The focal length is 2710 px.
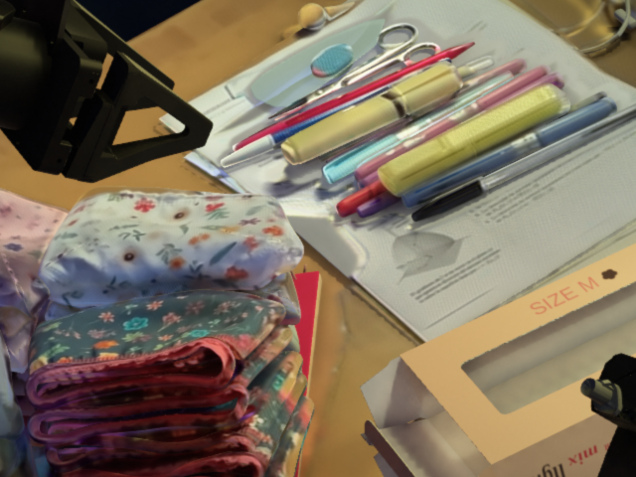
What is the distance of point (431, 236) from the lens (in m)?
1.54

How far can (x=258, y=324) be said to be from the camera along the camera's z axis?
135.9cm

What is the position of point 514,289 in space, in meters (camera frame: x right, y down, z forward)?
(0.108, 0.028, 1.485)

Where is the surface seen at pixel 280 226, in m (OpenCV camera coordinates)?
(-0.020, -0.007, 1.427)

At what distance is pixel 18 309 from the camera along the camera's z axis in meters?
1.43

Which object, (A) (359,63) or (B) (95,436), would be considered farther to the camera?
(A) (359,63)

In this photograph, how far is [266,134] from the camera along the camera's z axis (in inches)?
64.70

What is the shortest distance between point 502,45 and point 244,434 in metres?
0.41

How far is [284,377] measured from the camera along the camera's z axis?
1.39 m

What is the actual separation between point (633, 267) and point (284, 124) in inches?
15.69

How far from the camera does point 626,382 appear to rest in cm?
106.8

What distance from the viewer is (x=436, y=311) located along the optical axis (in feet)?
4.87

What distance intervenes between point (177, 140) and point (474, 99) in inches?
10.58

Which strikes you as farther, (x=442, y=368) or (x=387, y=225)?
(x=387, y=225)

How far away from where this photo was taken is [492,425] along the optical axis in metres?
1.23

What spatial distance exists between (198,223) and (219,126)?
24.1 centimetres

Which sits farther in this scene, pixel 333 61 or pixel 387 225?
pixel 333 61
